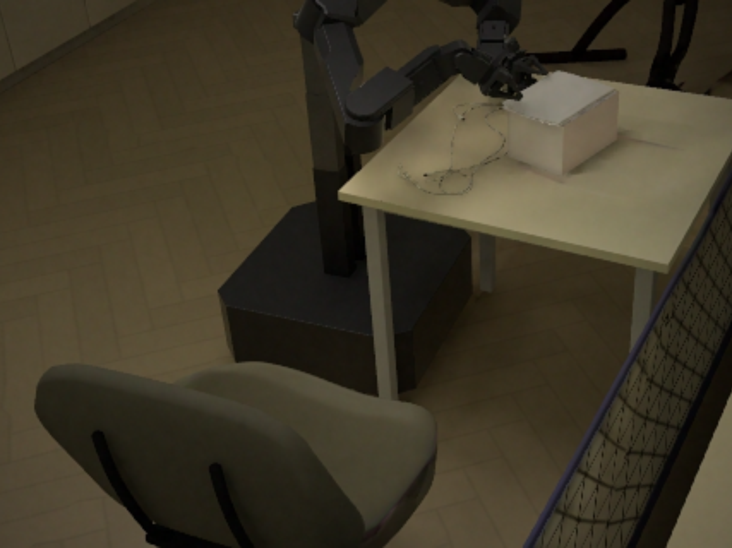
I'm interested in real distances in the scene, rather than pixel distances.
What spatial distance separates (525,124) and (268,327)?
96.6cm

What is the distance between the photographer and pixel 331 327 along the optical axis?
315.2cm

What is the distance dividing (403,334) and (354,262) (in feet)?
1.102

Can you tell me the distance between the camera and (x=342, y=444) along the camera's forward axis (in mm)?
2416

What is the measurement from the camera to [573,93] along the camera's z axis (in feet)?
9.152

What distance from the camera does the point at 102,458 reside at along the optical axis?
2.051 meters

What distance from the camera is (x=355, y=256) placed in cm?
340.9

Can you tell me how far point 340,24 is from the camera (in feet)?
8.719

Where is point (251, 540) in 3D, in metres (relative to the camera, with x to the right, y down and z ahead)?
(-0.214, 0.498, 2.157)

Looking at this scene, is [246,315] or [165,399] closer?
[165,399]

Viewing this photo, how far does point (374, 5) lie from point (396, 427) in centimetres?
108.3

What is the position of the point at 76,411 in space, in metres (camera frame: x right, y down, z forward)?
(-0.506, 0.241, 2.017)

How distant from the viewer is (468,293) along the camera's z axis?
3.554 meters

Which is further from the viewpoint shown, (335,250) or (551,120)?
(335,250)

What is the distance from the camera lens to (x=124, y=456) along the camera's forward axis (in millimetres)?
2077

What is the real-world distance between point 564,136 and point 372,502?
0.994 meters

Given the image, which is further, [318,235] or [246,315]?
[318,235]
